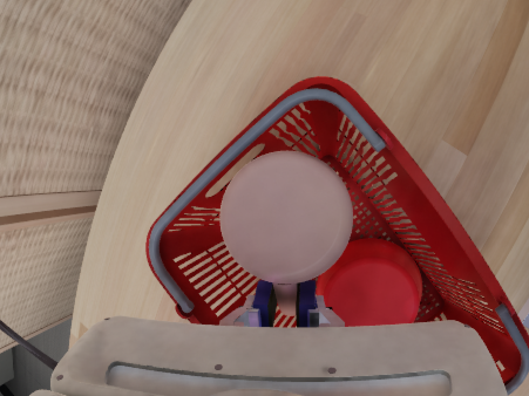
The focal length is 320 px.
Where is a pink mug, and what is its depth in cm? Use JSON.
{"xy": [280, 195], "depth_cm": 18.0}
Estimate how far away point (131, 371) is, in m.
0.11
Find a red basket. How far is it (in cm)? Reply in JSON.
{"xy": [467, 261], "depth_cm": 20.1}
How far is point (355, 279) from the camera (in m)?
0.30
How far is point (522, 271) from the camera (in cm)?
32.1
